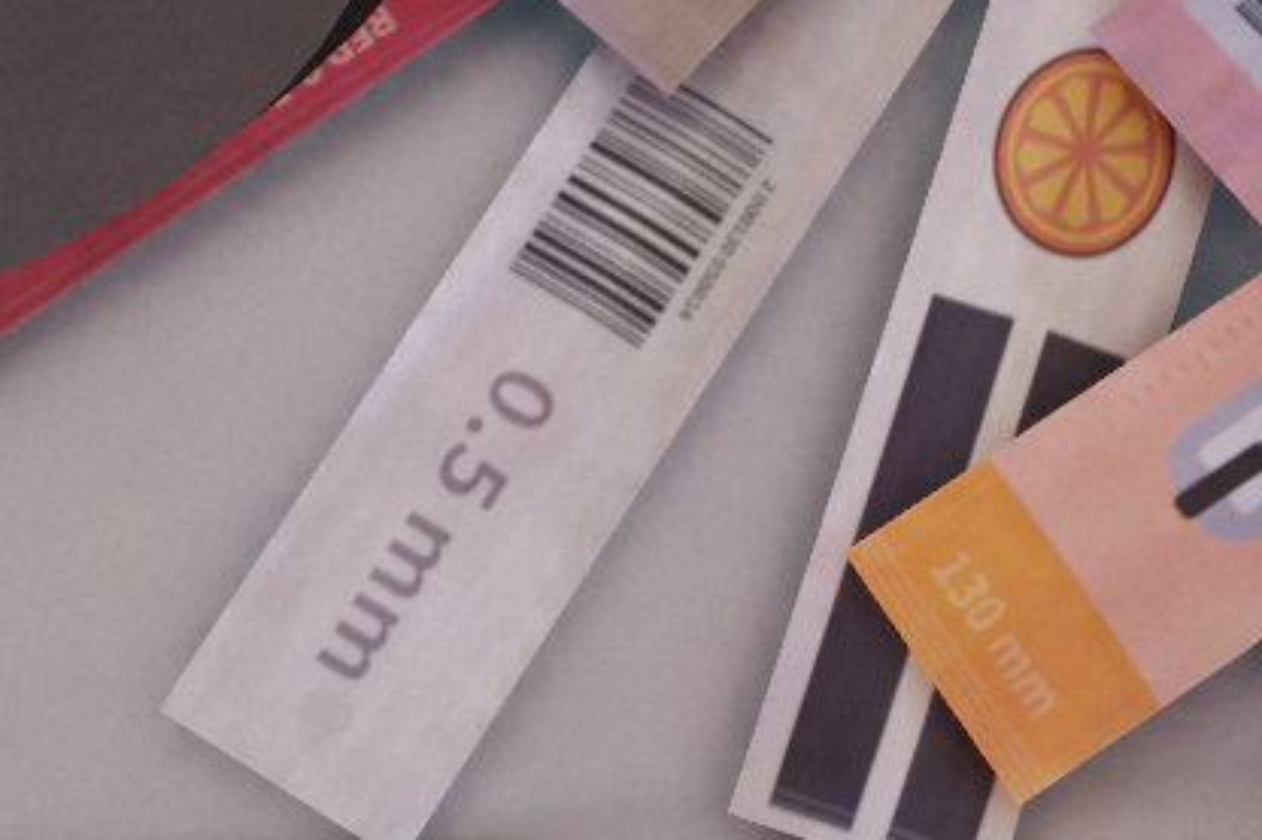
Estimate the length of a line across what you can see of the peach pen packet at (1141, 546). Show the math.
True size: about 2.8 cm
Opposite edges: (1053, 414), (1222, 666)
Size in the image = sqrt((1222 - 1053)^2 + (666 - 414)^2) = 303 px
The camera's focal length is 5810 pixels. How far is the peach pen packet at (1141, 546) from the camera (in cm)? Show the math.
Distance from the camera = focal length * true size / size in the image = 5810 * 2.8 / 303 = 53.7 cm
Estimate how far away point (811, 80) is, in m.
0.56
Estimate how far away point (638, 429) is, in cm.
55.3
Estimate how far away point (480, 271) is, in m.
0.56
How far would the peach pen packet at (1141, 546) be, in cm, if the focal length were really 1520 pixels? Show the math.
Distance from the camera = focal length * true size / size in the image = 1520 * 2.8 / 303 = 14.0 cm
